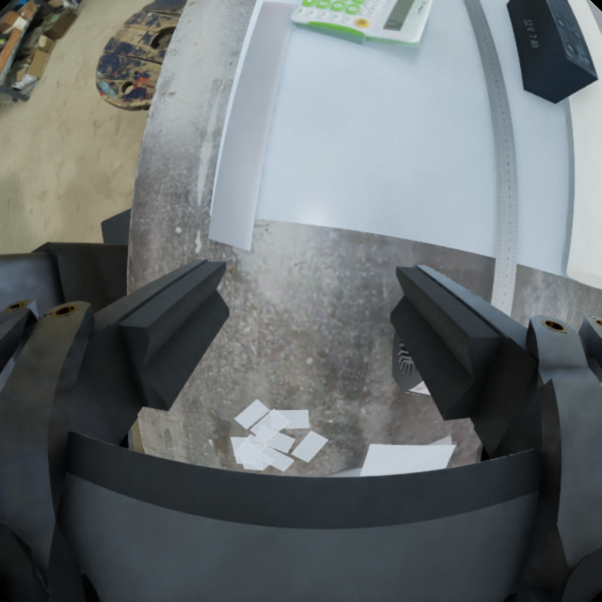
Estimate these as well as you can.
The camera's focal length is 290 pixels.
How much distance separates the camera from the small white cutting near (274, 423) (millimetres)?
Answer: Approx. 298 mm
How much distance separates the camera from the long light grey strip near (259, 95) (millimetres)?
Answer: Approx. 246 mm
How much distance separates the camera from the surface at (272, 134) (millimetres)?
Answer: Approx. 256 mm
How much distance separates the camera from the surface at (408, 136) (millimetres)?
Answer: Approx. 249 mm
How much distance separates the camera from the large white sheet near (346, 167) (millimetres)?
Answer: Approx. 258 mm
